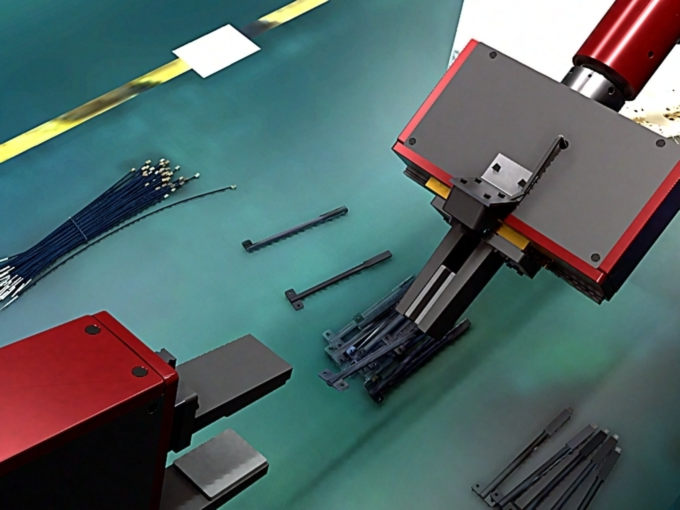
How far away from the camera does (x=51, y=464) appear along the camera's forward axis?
0.238 metres

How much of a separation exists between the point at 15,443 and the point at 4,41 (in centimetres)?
63.3

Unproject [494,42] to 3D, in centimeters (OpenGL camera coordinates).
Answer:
(15.8, 21.7, -80.5)

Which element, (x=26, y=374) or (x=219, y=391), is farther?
(x=219, y=391)

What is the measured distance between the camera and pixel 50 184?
2.138ft

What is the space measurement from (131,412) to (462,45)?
25.06 inches

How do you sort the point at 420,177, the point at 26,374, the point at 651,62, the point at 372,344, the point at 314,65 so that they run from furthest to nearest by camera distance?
1. the point at 314,65
2. the point at 372,344
3. the point at 420,177
4. the point at 651,62
5. the point at 26,374

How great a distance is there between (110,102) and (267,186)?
0.174 meters

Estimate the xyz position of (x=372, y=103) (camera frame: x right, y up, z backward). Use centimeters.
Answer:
(3.1, 14.3, -74.2)

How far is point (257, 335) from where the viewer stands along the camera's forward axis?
57.8 cm

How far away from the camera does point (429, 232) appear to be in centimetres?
65.1

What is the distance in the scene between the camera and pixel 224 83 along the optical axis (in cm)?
74.4

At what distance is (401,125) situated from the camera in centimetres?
72.7

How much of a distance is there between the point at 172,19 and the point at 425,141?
0.432 meters

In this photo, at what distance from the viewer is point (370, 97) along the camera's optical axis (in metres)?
0.748

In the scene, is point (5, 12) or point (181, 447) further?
point (5, 12)

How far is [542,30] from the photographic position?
82.4 centimetres

